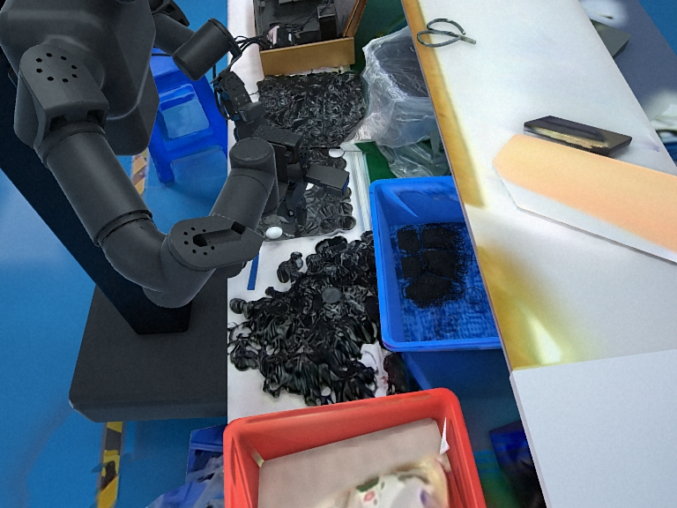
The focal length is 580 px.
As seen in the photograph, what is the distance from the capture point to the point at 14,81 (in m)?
0.952

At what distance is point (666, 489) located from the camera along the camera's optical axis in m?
0.622

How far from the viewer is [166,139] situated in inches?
89.84

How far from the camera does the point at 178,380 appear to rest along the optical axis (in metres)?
1.675

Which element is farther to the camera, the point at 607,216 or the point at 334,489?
the point at 334,489

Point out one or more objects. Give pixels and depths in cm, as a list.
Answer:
- dark grey sheet (315, 194): 136.2 cm
- red basket (331, 426): 97.6 cm
- blue basket (390, 198): 124.7 cm

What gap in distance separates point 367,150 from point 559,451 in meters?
0.915

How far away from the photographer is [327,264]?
124.0 cm

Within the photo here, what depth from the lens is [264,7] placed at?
5.579 ft

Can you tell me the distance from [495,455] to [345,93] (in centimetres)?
96.2

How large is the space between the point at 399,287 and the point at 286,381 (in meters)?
0.300

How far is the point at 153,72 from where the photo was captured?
2.076 m

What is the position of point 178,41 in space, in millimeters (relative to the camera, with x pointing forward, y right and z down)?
(1257, -345, -457)

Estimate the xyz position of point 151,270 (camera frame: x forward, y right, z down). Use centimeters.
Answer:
(75.5, -24.3, 2.1)

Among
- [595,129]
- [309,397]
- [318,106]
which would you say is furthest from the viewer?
[318,106]

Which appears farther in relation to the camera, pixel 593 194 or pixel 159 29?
pixel 159 29

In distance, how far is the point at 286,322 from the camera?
1161mm

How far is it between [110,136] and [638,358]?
0.922 m
